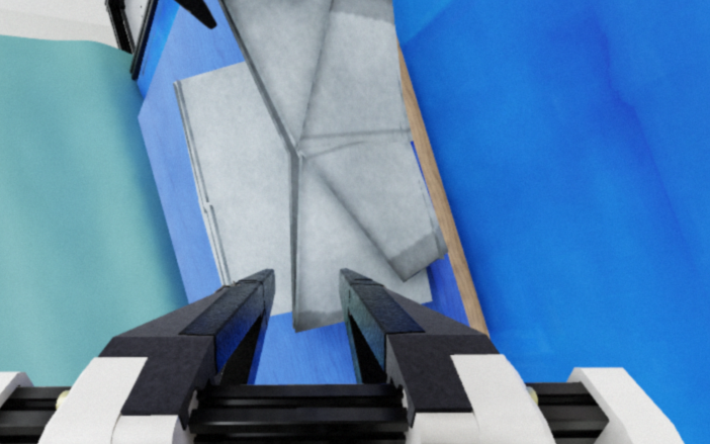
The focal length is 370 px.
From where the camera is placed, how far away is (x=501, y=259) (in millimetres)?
256

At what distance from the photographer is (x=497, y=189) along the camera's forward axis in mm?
253

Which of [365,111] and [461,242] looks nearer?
[365,111]

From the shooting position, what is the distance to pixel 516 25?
235 millimetres

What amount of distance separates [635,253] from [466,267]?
0.093m

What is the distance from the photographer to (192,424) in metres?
0.070

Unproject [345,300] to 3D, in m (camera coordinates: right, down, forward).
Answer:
(-0.005, 0.032, 0.143)

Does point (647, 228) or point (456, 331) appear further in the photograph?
point (647, 228)

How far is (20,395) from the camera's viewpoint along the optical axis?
7.1 centimetres

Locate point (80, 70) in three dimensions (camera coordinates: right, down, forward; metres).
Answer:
(-0.489, -0.264, 0.627)

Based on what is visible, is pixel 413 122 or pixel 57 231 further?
pixel 57 231

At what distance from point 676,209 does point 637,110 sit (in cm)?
5.1

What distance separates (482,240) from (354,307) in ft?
0.539

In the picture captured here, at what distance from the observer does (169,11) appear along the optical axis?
1.805 ft

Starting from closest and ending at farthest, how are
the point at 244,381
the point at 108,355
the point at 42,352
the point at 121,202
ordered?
1. the point at 108,355
2. the point at 244,381
3. the point at 42,352
4. the point at 121,202

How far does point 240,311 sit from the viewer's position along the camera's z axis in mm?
101

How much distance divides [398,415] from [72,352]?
2.003 feet

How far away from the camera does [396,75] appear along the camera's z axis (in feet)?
0.647

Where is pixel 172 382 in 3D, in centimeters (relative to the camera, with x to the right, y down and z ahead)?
(-3.7, 3.3, 6.8)

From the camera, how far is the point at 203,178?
0.247 m

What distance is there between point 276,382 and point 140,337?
31.5cm

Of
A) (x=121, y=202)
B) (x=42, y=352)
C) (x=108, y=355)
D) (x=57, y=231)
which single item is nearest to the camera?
(x=108, y=355)

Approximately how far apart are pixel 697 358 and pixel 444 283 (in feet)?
0.403
